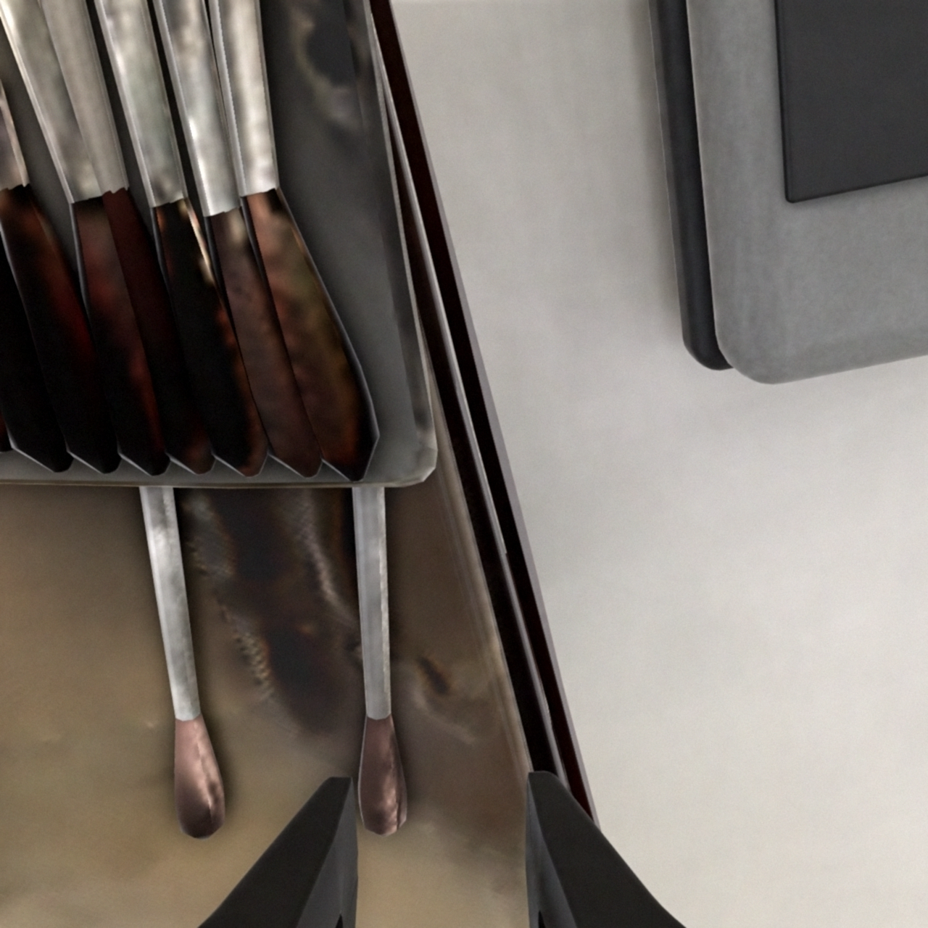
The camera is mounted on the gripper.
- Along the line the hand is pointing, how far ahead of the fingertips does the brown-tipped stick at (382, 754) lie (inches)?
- The brown-tipped stick at (382, 754): 0.4 inches.
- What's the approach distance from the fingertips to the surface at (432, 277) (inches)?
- 1.7 inches.
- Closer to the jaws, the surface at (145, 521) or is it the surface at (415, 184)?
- It's the surface at (145, 521).
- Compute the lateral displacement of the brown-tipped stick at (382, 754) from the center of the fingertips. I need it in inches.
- Should be 0.3 inches left.
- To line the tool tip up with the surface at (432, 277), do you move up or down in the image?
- Up.
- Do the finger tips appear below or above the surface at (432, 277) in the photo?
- In the photo, the finger tips are below the surface at (432, 277).
